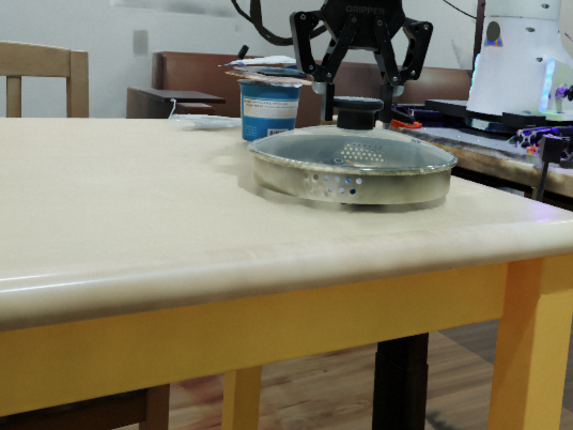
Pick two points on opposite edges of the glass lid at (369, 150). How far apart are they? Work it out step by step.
True size ≈ 20.1 cm
Opposite edges: (250, 143), (456, 156)
Size in pixels = √((456 − 250)² + (156 − 143)²) = 206 px
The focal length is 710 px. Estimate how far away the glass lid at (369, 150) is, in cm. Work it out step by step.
Depth = focal length × true size ÷ size in pixels = 710 × 20.1 ÷ 206 = 69.3 cm
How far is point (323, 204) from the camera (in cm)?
63.7
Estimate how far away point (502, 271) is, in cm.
67.4
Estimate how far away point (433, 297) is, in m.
0.63
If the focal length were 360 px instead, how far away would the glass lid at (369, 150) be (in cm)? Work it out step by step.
Depth = focal length × true size ÷ size in pixels = 360 × 20.1 ÷ 206 = 35.1 cm
